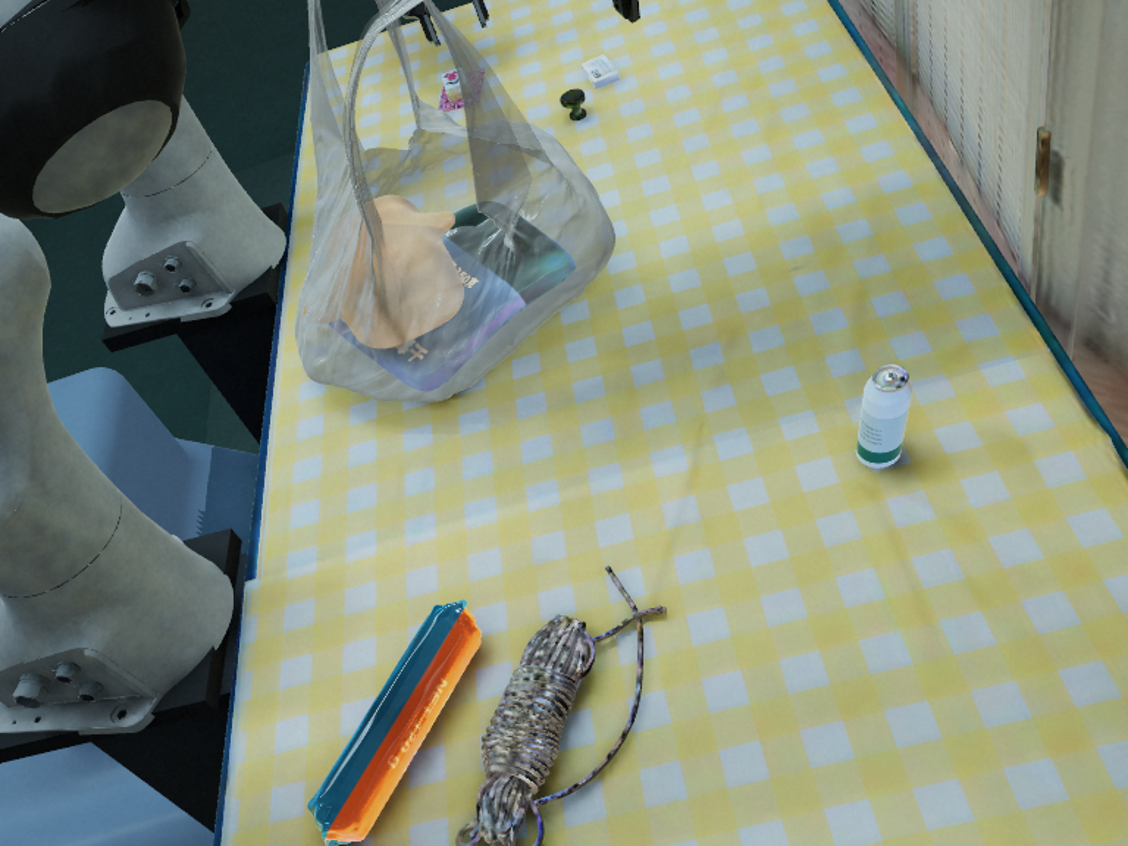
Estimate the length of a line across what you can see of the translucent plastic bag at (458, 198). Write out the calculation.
Real size ≈ 30.3 cm
Endpoints: (450, 396), (465, 36)
Size in the image = √((465 - 450)² + (396 - 36)²) = 360 px
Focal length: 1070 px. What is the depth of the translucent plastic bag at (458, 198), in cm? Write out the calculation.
Depth = focal length · real size / size in the image = 1070 · 30.3 / 360 = 90.1 cm
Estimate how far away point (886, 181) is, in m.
1.04
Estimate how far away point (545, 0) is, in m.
1.49
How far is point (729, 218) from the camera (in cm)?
107.0
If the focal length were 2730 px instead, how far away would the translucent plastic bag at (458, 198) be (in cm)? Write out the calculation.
Depth = focal length · real size / size in the image = 2730 · 30.3 / 360 = 229.8 cm
